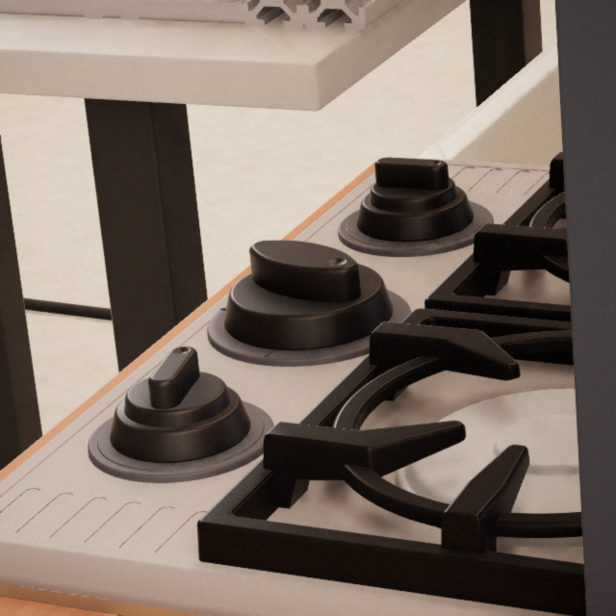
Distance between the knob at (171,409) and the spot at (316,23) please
19.4 inches
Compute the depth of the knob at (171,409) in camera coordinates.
24.9 inches
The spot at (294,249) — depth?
27.9 inches
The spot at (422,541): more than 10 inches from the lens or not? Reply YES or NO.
YES
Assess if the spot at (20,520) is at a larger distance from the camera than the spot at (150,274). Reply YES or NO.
NO
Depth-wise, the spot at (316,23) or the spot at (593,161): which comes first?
the spot at (593,161)
